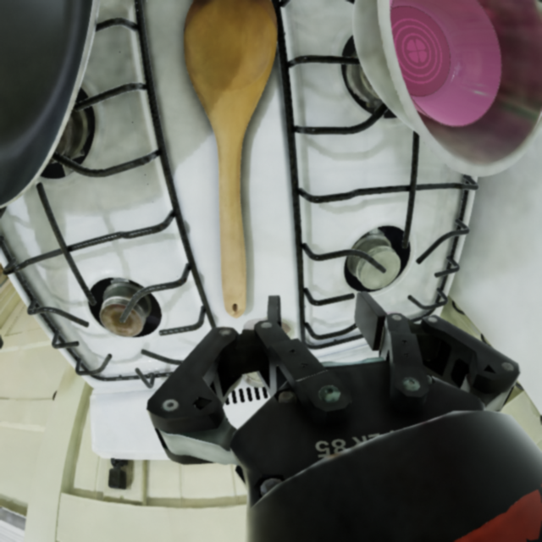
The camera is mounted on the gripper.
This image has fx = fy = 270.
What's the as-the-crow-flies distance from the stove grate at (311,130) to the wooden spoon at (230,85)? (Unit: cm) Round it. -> 7 centimeters
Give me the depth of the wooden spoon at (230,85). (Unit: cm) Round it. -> 17 centimeters
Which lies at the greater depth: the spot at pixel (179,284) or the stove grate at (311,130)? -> The spot at pixel (179,284)
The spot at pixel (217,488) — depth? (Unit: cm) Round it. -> 30 centimeters
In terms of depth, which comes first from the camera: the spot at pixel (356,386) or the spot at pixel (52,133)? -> The spot at pixel (356,386)
